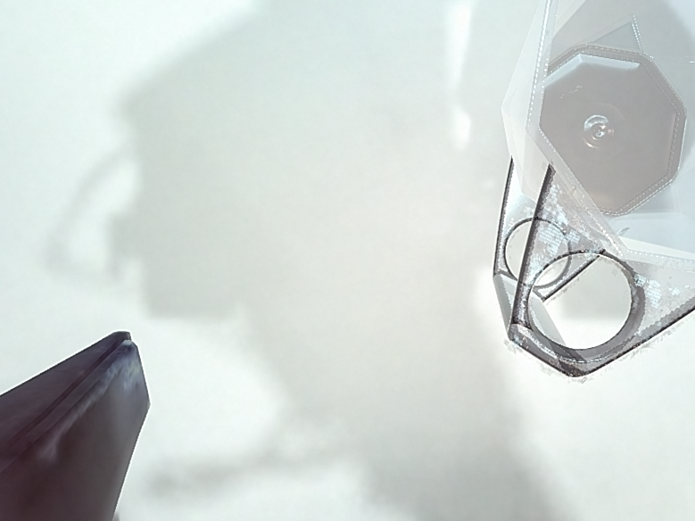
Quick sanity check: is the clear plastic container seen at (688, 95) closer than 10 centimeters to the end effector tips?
no
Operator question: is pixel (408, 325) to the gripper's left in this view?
yes
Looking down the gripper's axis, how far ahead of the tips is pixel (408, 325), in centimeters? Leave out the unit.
13.1
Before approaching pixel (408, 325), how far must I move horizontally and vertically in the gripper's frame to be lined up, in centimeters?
1.4 left / 8.2 down
